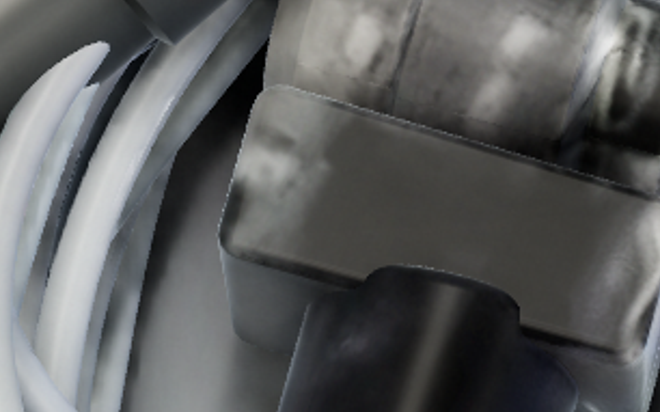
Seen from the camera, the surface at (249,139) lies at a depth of 59.8 cm.
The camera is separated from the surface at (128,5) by 59.2 cm.
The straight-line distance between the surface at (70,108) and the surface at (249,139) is 1.9 cm.
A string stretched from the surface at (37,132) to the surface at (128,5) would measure 1.7 cm.
